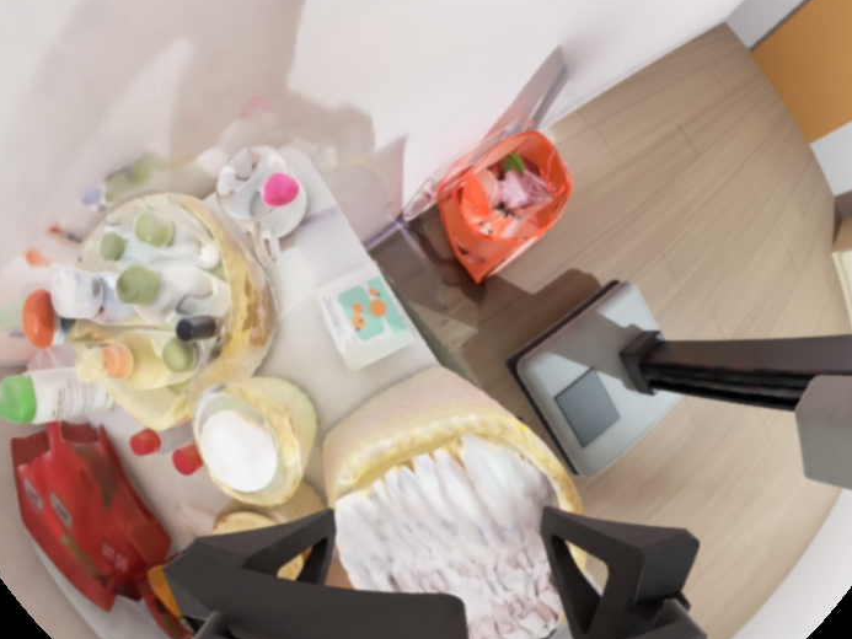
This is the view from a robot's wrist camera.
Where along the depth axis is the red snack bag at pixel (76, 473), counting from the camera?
Somewhere near 204 millimetres.
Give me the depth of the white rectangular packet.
269 millimetres, roughly.
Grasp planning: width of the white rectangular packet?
Probably around 55 millimetres.
